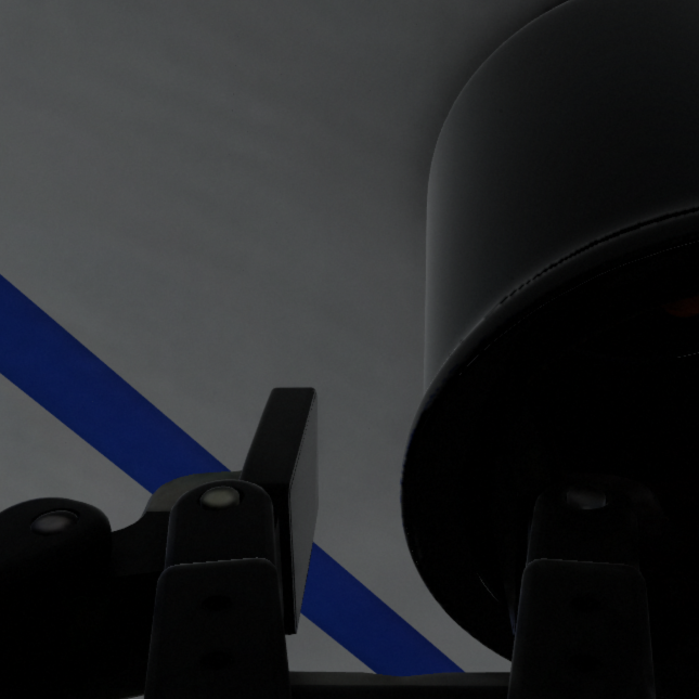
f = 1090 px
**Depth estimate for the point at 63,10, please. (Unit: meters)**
From the viewpoint of this photo, the point at 63,10 is 0.213 meters away.

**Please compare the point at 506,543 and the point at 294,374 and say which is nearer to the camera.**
The nearer to the camera, of the point at 506,543 and the point at 294,374, is the point at 506,543.

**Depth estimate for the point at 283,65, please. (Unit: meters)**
The estimated depth of the point at 283,65 from the camera is 0.218 meters.

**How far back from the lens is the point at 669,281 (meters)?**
Along the camera's viewing axis, the point at 669,281 is 0.134 meters out.

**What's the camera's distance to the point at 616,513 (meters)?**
The point at 616,513 sits 0.127 meters from the camera.

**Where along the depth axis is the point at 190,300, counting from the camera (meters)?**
The point at 190,300 sits 0.260 meters from the camera.

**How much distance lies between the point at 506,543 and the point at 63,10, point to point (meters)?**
The distance from the point at 506,543 to the point at 63,10 is 0.135 meters.

